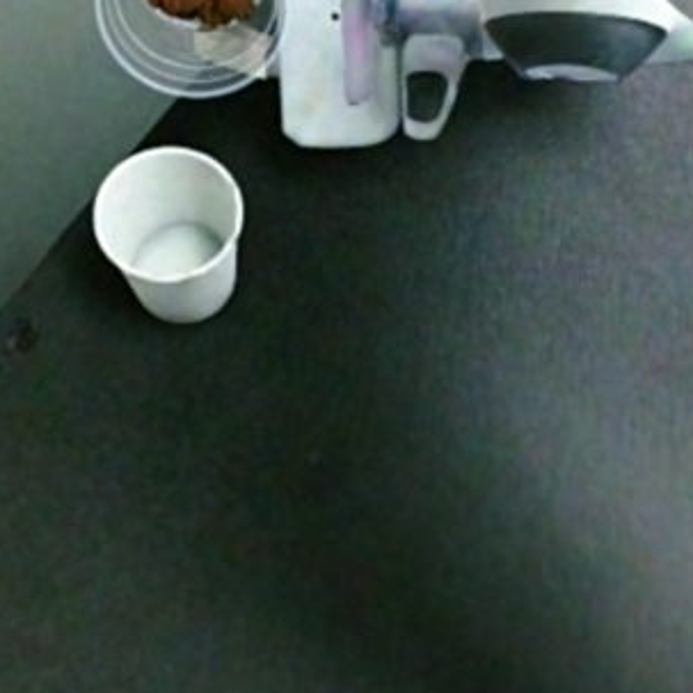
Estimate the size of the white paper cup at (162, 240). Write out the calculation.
Physical span ≈ 8.1 cm
Edge pixels: (121, 271), (237, 187)
Span in pixels = √((237 - 121)² + (271 - 187)²) = 143 px
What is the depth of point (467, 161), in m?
0.80
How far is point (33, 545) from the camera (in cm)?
69.7
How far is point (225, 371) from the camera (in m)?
0.74
